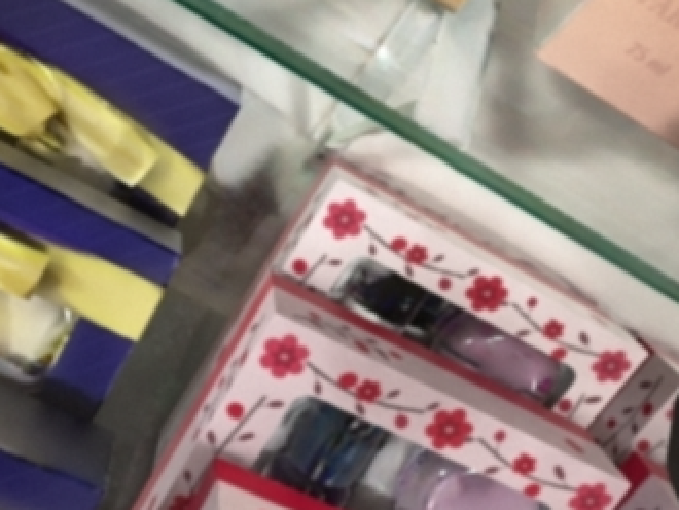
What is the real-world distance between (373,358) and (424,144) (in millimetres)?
114

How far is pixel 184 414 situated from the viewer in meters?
0.34

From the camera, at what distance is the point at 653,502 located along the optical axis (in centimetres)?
32.1

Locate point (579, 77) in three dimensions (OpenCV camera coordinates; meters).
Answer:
(0.067, -0.050, 0.206)

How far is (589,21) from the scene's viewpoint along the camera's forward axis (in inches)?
7.58

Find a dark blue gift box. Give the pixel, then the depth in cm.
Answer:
[52, 317], 25.0 cm

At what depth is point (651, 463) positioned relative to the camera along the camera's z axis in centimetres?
34.1

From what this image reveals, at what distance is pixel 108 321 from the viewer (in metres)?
0.25

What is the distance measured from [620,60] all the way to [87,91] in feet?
0.62

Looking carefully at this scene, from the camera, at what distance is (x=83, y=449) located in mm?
233

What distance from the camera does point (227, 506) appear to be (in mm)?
238

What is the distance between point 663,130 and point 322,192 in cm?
13.8

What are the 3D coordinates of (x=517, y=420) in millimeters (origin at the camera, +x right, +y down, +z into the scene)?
(70, 66, 293)

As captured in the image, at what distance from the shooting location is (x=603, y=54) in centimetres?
19.9
